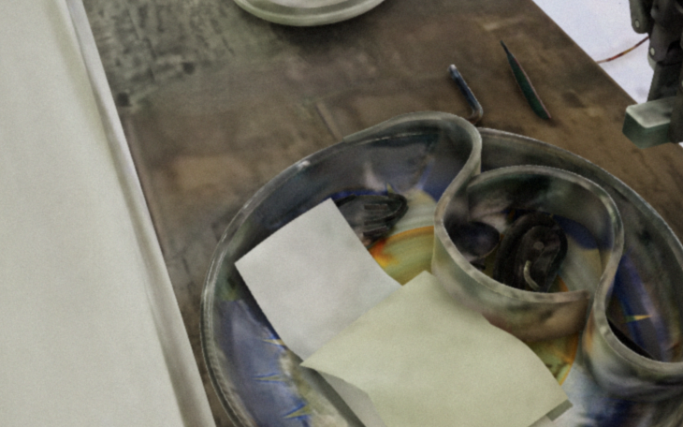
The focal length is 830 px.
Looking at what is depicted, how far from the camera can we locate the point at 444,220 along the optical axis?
1.642 ft

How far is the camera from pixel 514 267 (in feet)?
1.645

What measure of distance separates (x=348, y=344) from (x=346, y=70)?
0.906ft

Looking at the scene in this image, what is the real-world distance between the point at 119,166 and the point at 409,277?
0.291 meters

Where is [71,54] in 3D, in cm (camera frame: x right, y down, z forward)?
(-19.7, -11.6, 60.1)

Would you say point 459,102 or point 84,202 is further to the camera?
point 459,102

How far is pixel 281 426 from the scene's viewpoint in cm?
43.7

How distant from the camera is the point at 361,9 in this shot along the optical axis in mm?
703

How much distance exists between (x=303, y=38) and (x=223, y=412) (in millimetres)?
351

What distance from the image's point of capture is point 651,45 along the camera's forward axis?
1.472ft

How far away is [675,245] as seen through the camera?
0.473m

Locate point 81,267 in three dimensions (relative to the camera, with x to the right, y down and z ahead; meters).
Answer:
(-0.087, 0.018, 0.276)

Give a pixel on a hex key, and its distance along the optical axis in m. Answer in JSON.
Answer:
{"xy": [459, 80], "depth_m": 0.635}

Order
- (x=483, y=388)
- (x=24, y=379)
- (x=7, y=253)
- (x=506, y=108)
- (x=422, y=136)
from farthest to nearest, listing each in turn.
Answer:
(x=506, y=108)
(x=422, y=136)
(x=483, y=388)
(x=7, y=253)
(x=24, y=379)

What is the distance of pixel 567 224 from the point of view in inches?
20.51

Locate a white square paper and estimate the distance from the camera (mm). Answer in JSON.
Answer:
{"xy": [318, 289], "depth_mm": 497}

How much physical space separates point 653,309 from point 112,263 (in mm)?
297

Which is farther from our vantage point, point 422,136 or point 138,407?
point 422,136

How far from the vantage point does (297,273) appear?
49.8 cm
